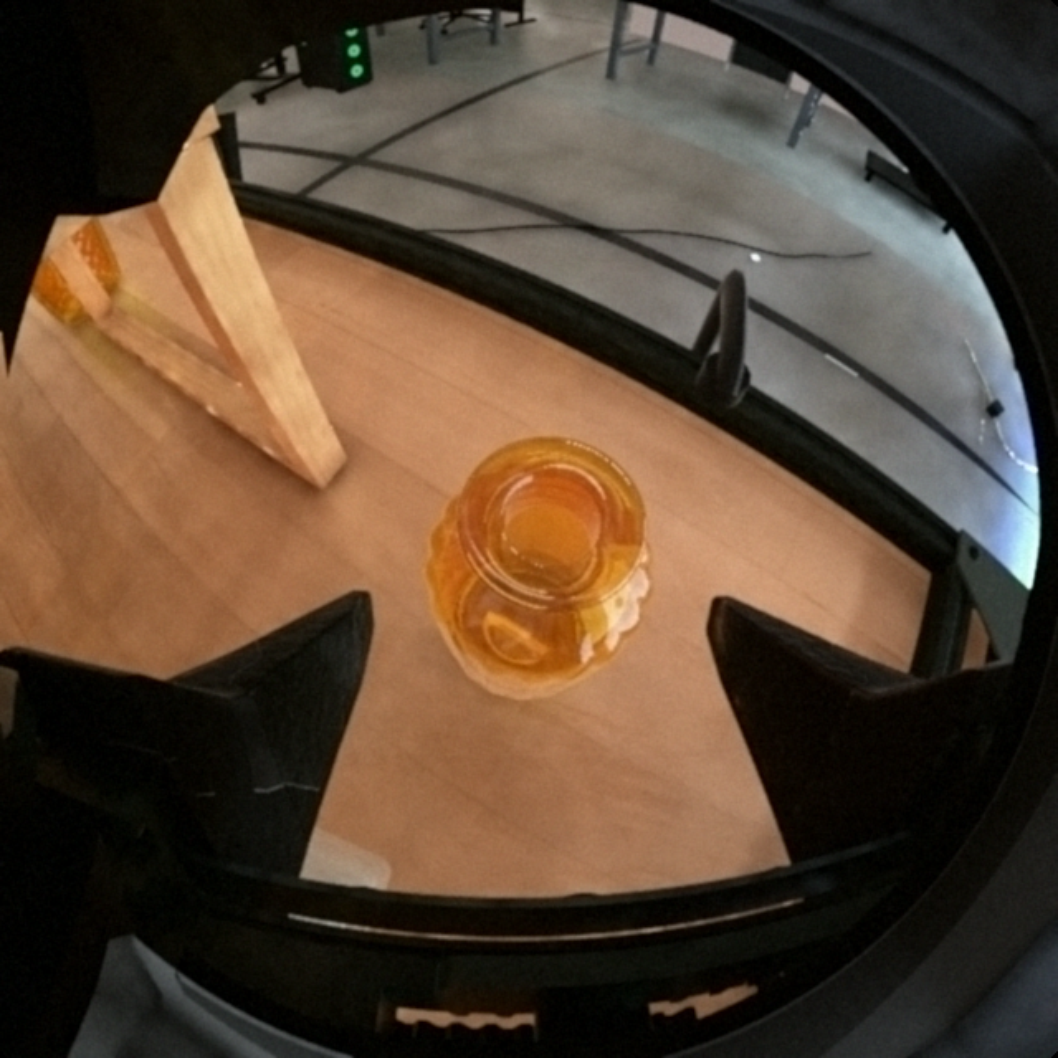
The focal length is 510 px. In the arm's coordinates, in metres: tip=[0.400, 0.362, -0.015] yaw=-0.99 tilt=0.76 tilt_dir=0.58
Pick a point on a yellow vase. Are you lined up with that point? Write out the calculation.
Yellow vase: pixel (543, 526)
Where the gripper would land if lowered straight down: (528, 659)
Gap right in the image ≈ 0.003 m
Gap up in the image ≈ 0.040 m
Image right, in the arm's axes = (cos(yaw), sin(yaw)) = (cos(-0.99), sin(-0.99)) = (0.549, -0.836)
Image up, in the arm's axes = (-sin(yaw), cos(yaw)) = (0.836, 0.549)
Move = gap right × image right + gap up × image up = 0.003 × (0.549, -0.836) + 0.040 × (0.836, 0.549) = (0.035, 0.019) m
Target = tip + move = (0.400, 0.362) + (0.035, 0.019) = (0.435, 0.381) m
Length of the move = √(0.035² + 0.019²) = 0.040 m
Lined up (within 0.02 m)? 0.040 ≥ 0.02, so no
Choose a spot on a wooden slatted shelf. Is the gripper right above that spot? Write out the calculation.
Wooden slatted shelf: pixel (278, 415)
Where the gripper would land if lowered straight down: (528, 659)
Gap right in the image ≈ -0.088 m
Gap up in the image ≈ 0.070 m
Image right, in the arm's axes = (cos(yaw), sin(yaw)) = (cos(-0.99), sin(-0.99)) = (0.549, -0.836)
Image up, in the arm's axes = (-sin(yaw), cos(yaw)) = (0.836, 0.549)
Move = gap right × image right + gap up × image up = -0.088 × (0.549, -0.836) + 0.070 × (0.836, 0.549) = (0.010, 0.112) m
Target = tip + move = (0.400, 0.362) + (0.010, 0.112) = (0.410, 0.474) m
Length of the move = √(0.010² + 0.112²) = 0.112 m
Lined up (within 0.02 m)? 0.112 ≥ 0.02, so no
